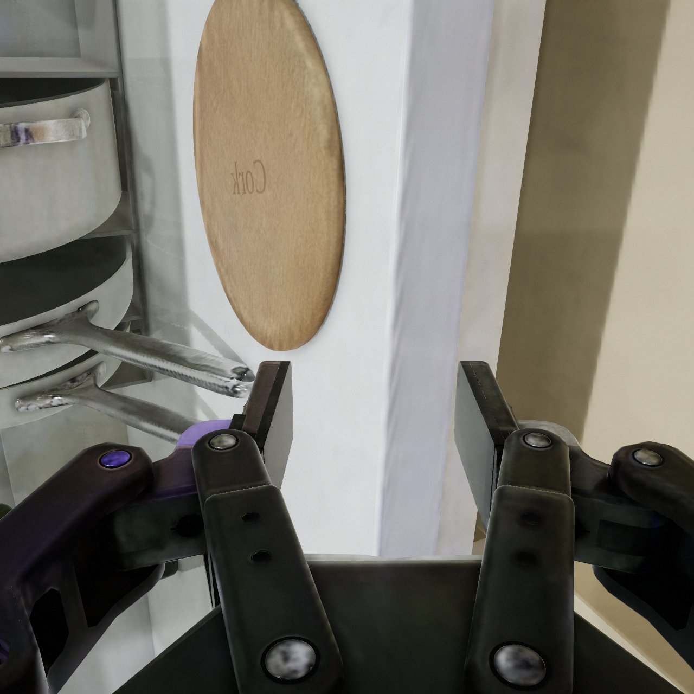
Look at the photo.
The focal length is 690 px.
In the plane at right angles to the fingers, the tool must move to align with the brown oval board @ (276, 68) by 0.038m to the left and 0.070m up.
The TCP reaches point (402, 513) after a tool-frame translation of 0.019m to the right, 0.123m down and 0.109m forward.
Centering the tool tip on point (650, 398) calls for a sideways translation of 0.167m to the right.
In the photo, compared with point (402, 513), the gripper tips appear higher.
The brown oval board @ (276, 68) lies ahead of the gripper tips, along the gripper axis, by 0.175m.
